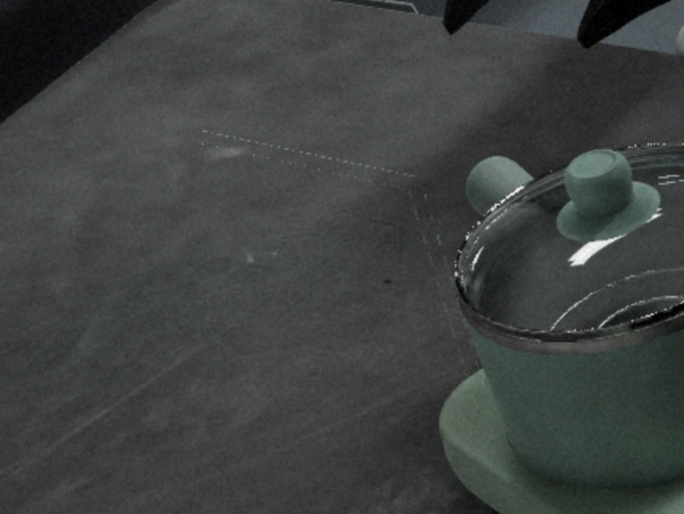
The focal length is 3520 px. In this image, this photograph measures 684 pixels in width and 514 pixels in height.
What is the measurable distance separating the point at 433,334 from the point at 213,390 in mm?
124

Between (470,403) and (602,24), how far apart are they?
0.250m

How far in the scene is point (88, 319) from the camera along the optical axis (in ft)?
6.642

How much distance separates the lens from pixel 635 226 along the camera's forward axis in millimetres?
1621

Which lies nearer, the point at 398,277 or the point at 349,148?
the point at 398,277

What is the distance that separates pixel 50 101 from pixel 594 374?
75.4 centimetres

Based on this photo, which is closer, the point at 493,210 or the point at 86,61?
the point at 493,210

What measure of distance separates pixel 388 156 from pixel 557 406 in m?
0.484

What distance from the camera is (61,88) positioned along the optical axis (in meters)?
2.282

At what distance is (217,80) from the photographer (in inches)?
87.69

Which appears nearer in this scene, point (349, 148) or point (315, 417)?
point (315, 417)

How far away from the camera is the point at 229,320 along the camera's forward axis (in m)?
1.977

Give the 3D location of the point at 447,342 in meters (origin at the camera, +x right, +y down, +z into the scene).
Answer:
(0.057, 0.046, 1.891)

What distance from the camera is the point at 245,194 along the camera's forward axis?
2.093m

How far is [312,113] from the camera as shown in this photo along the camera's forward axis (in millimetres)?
2153

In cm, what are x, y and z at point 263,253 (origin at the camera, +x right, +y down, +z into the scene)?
(-4.5, -0.2, 202.8)

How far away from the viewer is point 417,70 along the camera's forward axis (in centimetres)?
216.0
